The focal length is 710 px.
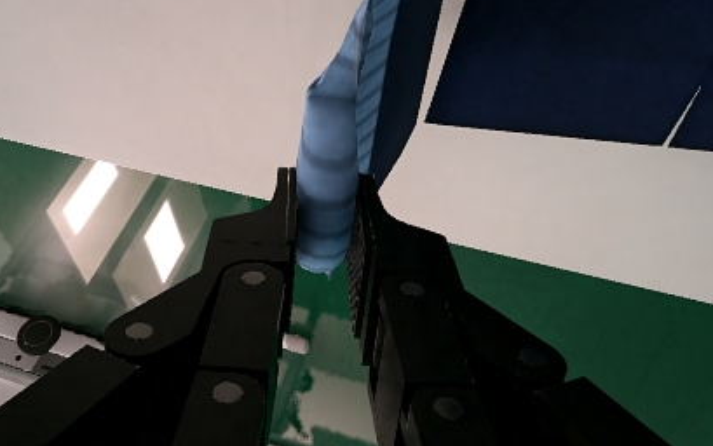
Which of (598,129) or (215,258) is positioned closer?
(215,258)

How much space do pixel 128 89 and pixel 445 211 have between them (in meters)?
0.190

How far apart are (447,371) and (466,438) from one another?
0.040ft

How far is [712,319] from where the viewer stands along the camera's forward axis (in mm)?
1571

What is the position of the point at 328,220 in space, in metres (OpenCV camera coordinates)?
(-0.006, -0.001, 0.145)

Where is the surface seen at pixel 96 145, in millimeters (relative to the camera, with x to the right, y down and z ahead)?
(-166, -49, 442)

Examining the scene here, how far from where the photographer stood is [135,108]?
40.3 centimetres

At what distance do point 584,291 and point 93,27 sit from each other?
1.433 m

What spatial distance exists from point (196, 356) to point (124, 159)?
1.198 ft

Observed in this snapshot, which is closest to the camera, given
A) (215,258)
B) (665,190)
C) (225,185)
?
(215,258)

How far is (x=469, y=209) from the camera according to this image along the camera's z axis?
1.277 ft

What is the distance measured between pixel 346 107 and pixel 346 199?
1.9 cm

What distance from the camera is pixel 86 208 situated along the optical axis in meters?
1.974

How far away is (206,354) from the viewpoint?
3.88 inches

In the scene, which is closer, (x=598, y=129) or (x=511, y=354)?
(x=511, y=354)

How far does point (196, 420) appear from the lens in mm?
88

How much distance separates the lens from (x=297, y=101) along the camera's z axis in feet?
1.189

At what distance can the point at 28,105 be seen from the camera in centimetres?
43.0

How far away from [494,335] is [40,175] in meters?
2.013

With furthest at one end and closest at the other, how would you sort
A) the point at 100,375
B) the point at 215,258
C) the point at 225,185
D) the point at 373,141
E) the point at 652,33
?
the point at 225,185
the point at 652,33
the point at 373,141
the point at 215,258
the point at 100,375

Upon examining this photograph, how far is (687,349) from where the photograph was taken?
167.4cm

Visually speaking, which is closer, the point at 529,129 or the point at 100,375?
the point at 100,375

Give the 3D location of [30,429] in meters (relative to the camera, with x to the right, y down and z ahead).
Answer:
(-0.039, 0.025, 0.083)
